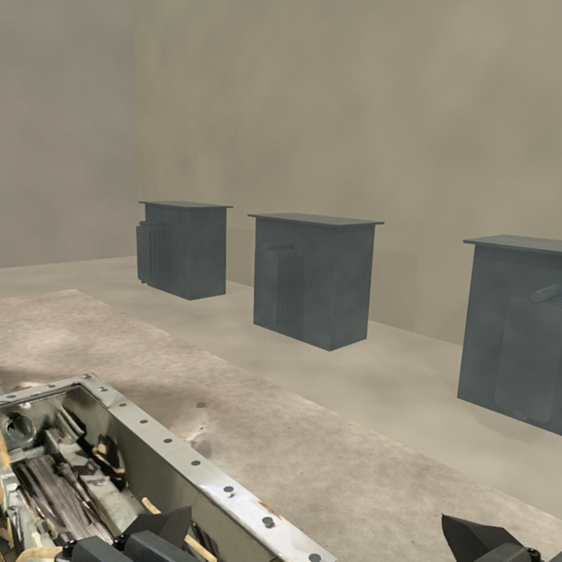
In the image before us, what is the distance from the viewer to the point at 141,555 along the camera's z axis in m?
0.124

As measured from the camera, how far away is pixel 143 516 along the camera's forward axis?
168mm

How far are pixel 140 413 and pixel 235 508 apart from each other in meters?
0.315

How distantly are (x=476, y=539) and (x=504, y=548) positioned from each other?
0.035 m

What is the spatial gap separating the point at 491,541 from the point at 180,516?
0.359 ft

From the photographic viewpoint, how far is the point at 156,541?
125 millimetres

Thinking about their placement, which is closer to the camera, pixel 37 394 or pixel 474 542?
pixel 474 542

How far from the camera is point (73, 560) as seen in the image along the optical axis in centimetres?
12.6

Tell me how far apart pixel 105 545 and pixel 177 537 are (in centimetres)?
6.1

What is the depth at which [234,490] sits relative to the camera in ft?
2.184

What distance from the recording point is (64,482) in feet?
2.578

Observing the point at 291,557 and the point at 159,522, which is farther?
the point at 291,557

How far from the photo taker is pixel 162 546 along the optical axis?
0.122m

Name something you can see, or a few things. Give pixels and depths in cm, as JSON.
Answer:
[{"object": "grey rectangular metal housing", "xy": [290, 550], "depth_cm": 56.2}]

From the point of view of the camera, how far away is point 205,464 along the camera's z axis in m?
0.724

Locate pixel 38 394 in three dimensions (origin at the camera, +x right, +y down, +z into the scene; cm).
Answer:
(-47.4, 22.1, 93.3)

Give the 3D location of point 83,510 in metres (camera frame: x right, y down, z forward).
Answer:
(-0.300, 0.348, 0.723)

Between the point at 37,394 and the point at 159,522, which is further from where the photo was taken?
the point at 37,394
